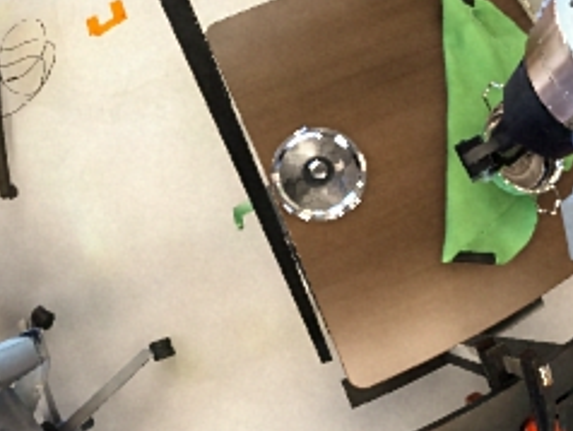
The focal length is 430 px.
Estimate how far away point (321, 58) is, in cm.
46.6
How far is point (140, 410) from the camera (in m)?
1.051
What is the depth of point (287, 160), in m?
0.439
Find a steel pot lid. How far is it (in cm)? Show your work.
Pixel: (309, 157)
Edge pixels: (269, 174), (365, 174)
Size in the image = 365 − 269 = 96 px
Real size ≈ 9.8 cm
Distance = focal length × real size / size in the image = 430 × 9.8 / 96 = 43.9 cm
